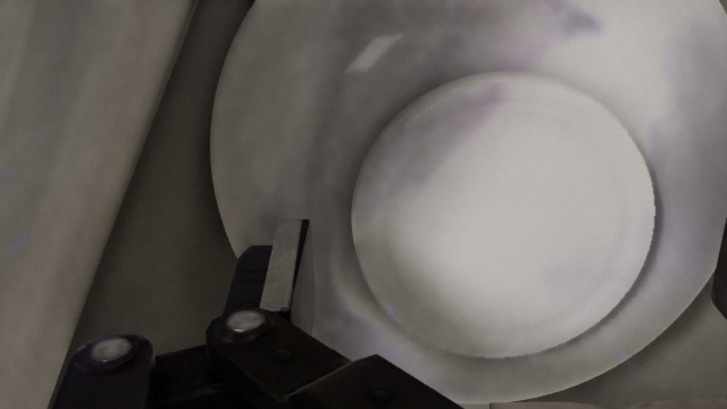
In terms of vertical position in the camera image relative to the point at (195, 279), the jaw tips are further up.
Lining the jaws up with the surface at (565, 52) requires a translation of 1.5 cm to the right and 3.5 cm up.
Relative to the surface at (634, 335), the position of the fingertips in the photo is higher.
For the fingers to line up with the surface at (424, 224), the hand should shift 1.7 cm to the left.
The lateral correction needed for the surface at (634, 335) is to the right.
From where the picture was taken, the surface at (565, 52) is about 17.6 cm away.
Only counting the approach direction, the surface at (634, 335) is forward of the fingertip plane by 2.3 cm.
